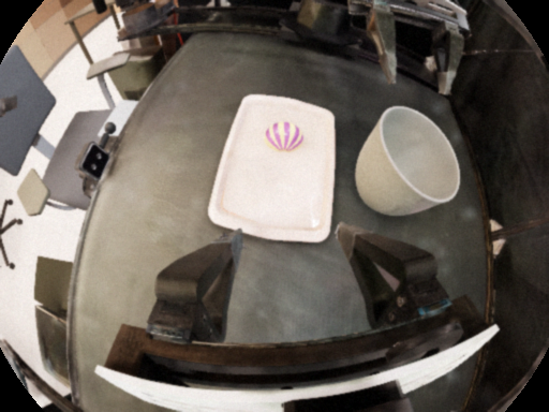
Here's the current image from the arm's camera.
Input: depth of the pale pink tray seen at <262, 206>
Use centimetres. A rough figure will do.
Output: 26
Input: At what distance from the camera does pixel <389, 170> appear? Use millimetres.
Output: 181
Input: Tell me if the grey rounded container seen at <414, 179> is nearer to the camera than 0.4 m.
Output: Yes.
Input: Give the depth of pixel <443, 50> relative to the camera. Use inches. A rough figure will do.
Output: 6
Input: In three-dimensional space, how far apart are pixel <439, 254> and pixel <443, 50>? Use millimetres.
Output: 301
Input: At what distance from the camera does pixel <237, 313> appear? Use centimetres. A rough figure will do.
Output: 22
